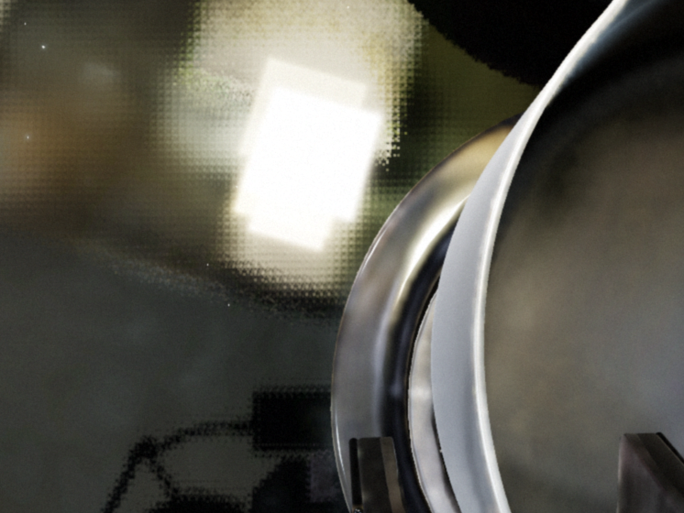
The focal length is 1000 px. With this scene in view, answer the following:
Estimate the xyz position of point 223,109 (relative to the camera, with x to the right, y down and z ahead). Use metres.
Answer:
(-0.037, -0.046, 0.312)

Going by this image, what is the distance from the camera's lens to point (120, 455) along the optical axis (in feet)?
0.966

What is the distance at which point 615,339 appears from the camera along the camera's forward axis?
0.283m

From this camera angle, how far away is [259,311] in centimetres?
30.2

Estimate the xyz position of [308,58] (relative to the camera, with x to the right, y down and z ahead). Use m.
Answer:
(-0.010, -0.062, 0.315)

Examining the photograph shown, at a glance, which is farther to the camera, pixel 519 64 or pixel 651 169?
pixel 519 64

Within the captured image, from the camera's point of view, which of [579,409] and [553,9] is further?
[553,9]

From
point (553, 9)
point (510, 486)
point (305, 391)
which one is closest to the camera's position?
point (510, 486)

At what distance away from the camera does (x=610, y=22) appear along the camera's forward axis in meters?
0.218

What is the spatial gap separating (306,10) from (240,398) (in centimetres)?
12.3

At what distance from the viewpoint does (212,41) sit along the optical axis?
1.035ft

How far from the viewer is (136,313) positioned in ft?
0.988

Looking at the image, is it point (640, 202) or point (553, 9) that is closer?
point (640, 202)

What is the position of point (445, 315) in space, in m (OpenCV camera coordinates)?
(0.025, 0.014, 0.243)

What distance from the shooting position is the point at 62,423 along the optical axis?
29.6 cm

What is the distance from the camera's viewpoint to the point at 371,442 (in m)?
0.161

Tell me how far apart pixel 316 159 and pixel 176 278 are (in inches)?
2.21

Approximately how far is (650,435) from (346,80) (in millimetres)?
180

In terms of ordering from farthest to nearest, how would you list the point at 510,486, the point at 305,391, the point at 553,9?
the point at 553,9 > the point at 305,391 > the point at 510,486

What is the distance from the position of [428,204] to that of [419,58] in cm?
4.8

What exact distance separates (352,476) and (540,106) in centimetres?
9.1

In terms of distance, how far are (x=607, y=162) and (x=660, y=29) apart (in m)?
0.040

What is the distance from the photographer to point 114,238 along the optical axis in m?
0.305
